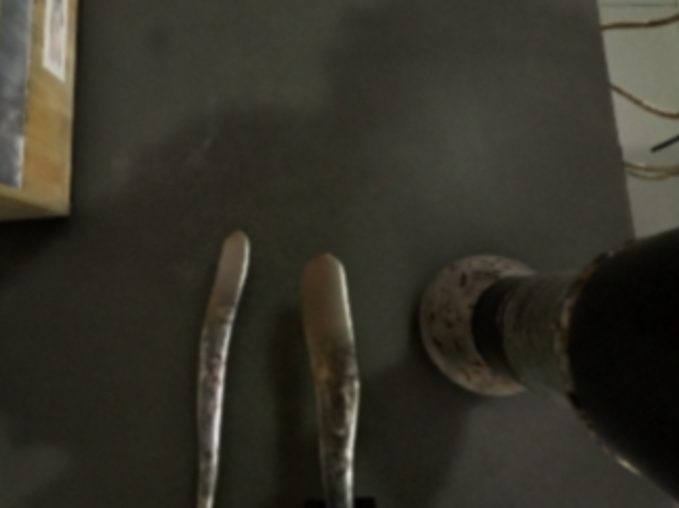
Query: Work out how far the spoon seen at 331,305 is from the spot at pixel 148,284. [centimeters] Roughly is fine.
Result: about 10 cm
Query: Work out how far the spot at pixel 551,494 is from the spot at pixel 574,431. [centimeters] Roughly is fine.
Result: about 3 cm
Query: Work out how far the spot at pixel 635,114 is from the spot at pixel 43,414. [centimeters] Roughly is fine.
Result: about 154 cm
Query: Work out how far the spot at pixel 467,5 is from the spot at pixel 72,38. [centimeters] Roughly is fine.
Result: about 21 cm
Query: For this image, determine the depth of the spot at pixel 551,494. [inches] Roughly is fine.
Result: about 6 in
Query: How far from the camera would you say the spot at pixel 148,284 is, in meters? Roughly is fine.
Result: about 0.16 m
